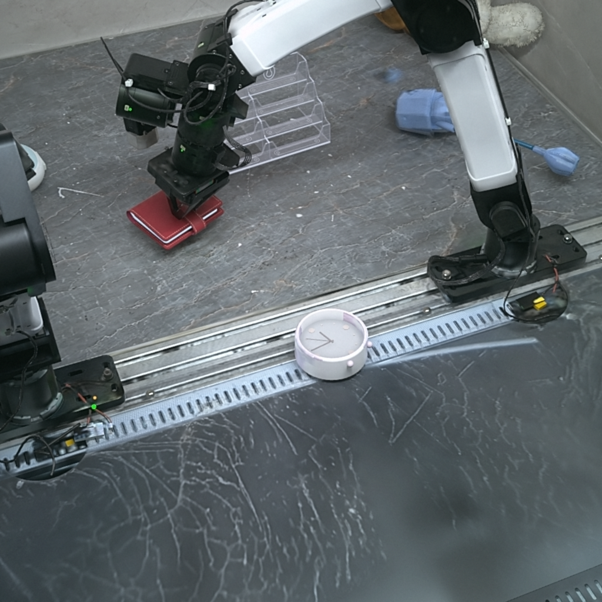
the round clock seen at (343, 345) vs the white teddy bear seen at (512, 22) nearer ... round clock
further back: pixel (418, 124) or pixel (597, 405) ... pixel (418, 124)
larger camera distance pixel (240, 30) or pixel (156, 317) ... pixel (156, 317)
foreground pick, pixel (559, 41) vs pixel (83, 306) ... pixel (83, 306)
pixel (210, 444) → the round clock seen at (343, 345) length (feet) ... 0.6
